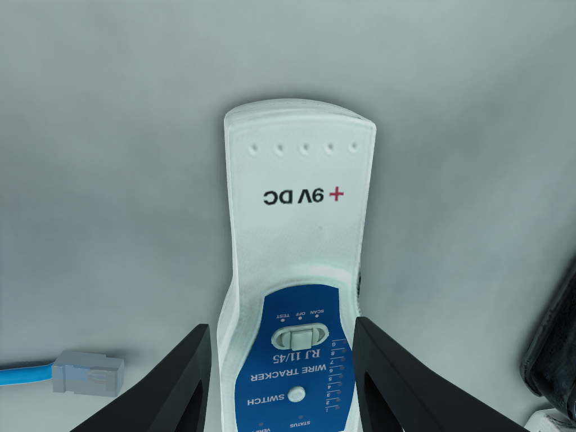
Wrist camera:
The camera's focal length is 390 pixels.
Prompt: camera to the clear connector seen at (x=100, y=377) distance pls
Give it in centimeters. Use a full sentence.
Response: The camera sees the clear connector seen at (x=100, y=377) at a depth of 13.6 cm.

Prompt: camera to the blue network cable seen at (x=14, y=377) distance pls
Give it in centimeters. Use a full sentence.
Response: The camera sees the blue network cable seen at (x=14, y=377) at a depth of 13.5 cm.

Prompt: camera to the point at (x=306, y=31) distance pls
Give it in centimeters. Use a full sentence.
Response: The camera sees the point at (x=306, y=31) at a depth of 11.5 cm.

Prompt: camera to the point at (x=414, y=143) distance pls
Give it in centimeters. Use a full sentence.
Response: The camera sees the point at (x=414, y=143) at a depth of 13.8 cm.

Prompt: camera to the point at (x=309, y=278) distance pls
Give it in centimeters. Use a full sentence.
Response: The camera sees the point at (x=309, y=278) at a depth of 11.8 cm.

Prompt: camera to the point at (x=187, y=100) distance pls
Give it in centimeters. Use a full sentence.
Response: The camera sees the point at (x=187, y=100) at a depth of 11.6 cm.

